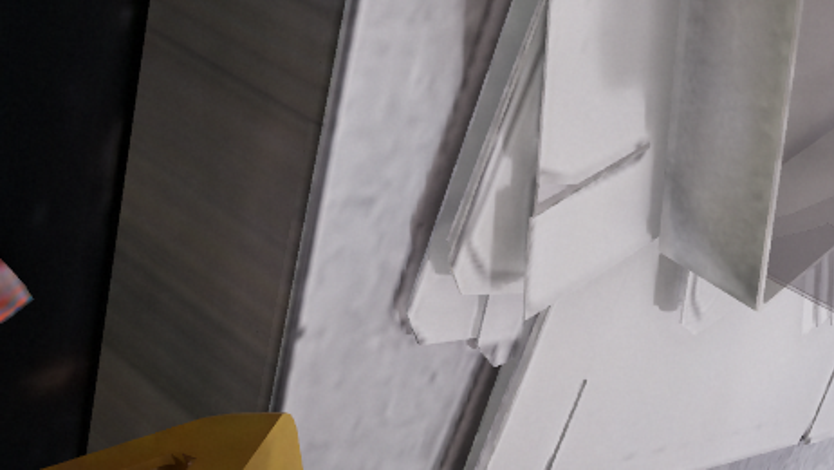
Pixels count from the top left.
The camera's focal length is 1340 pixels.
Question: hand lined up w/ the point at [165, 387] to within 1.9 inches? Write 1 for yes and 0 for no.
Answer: 0

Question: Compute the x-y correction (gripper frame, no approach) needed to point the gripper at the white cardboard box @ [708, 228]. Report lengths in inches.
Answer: Right 0.6 inches / down 1.5 inches

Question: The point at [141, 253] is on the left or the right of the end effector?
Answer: Left

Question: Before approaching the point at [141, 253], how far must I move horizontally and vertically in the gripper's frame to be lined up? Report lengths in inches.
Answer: Left 2.2 inches / down 1.3 inches

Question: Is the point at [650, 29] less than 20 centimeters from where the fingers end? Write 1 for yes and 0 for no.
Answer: 1

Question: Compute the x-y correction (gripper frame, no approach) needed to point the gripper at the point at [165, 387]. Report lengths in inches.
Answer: Left 2.1 inches / down 1.8 inches

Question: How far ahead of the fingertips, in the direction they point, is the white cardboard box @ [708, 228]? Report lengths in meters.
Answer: Roughly 0.081 meters

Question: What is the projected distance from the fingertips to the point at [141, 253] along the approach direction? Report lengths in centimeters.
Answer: Roughly 6.8 centimeters

